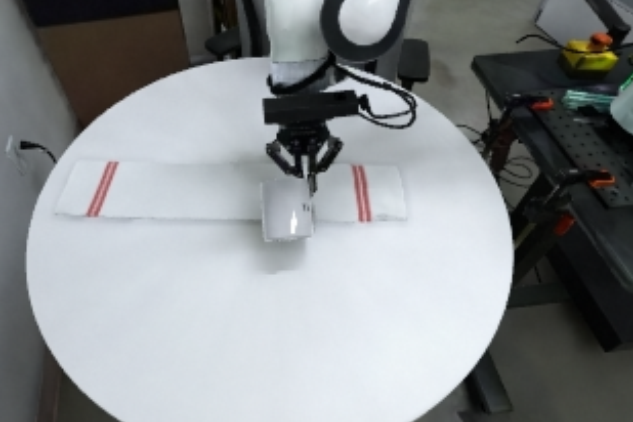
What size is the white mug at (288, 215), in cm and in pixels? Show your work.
True size: about 9.6 cm
Endpoints: (286, 178), (290, 239)
Apparent size = sqrt((290 - 286)^2 + (239 - 178)^2) = 61 px
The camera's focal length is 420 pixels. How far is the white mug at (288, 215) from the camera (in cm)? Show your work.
Distance = focal length * true size / apparent size = 420 * 9.6 / 61 = 66.1 cm
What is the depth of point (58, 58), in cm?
165.9
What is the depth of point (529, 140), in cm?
81.2
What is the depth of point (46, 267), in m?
0.721
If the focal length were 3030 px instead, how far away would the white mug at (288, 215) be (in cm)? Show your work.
Distance = focal length * true size / apparent size = 3030 * 9.6 / 61 = 476.9 cm
